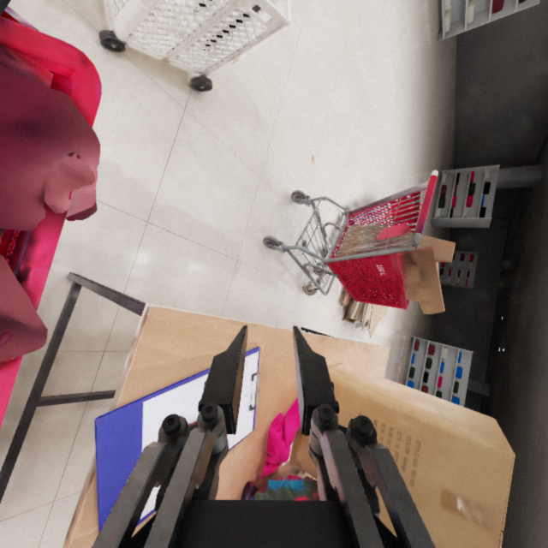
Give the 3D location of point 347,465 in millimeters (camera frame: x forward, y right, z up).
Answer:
(71, 21, -56)

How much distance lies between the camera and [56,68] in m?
0.239

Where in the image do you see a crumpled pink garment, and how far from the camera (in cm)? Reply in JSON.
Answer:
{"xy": [276, 435], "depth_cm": 69.5}

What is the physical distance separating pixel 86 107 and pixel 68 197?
94mm

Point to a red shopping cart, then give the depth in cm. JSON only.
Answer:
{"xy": [379, 266], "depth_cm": 142.7}

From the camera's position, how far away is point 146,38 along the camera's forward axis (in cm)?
90.6

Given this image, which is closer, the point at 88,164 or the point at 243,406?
the point at 88,164

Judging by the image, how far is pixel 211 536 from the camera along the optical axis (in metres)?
0.063

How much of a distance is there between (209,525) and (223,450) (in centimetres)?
3.3

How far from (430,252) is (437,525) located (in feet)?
3.340

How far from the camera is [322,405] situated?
0.092 meters

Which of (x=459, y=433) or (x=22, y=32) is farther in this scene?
(x=459, y=433)

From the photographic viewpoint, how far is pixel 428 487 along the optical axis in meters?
0.627

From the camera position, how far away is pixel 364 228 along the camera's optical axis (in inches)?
66.99

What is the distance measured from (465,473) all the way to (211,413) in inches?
32.57

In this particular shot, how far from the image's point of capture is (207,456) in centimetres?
8.2

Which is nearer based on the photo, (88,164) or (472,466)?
(88,164)

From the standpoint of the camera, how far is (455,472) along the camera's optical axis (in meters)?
0.605

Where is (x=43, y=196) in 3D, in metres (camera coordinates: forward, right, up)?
(0.231, -0.219, 0.073)
